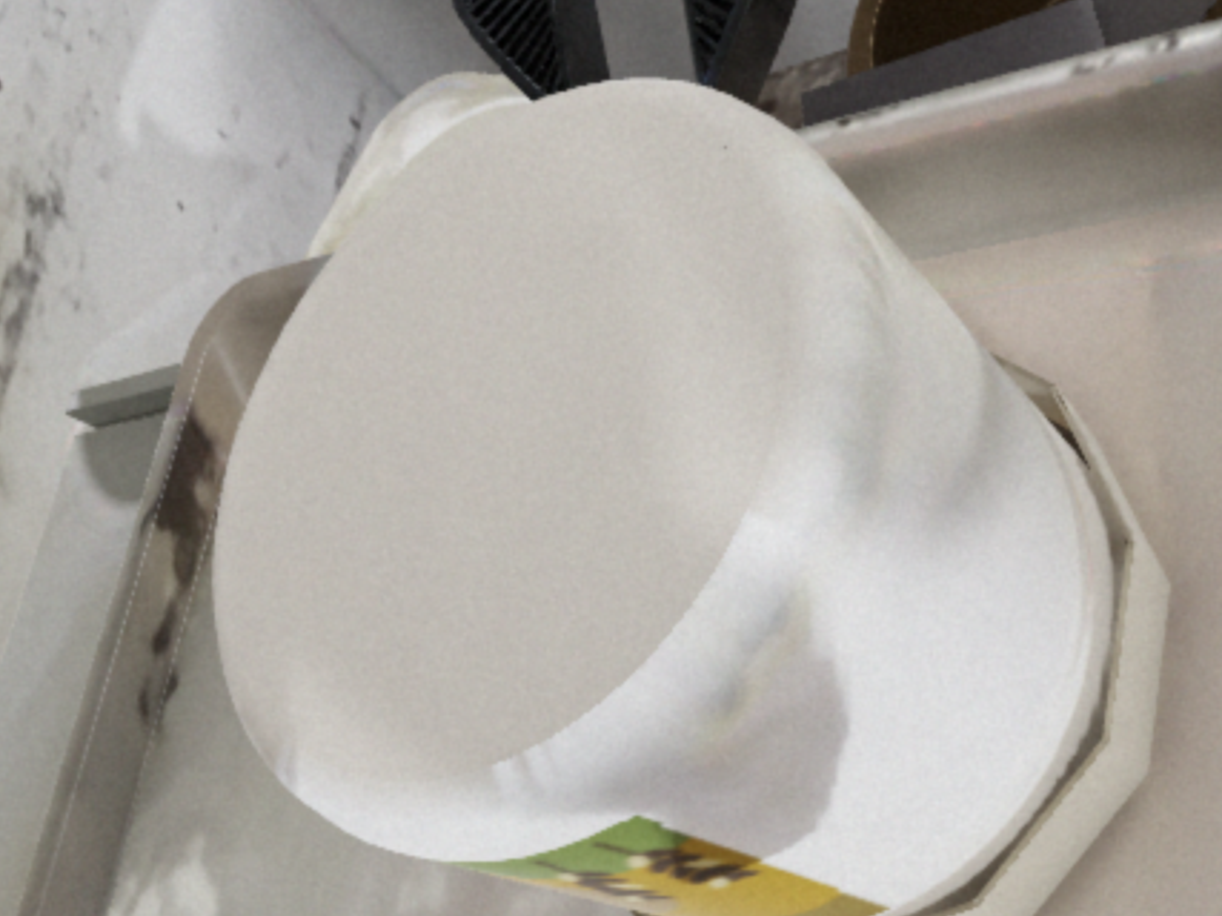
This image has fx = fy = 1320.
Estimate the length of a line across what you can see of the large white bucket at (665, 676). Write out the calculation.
Real span ≈ 12.4 cm
Edges: (417, 855), (950, 309)
Span in the image = √((950 - 417)² + (855 - 309)²) = 763 px
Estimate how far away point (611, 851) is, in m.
0.208
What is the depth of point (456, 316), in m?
0.244
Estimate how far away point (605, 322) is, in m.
0.219
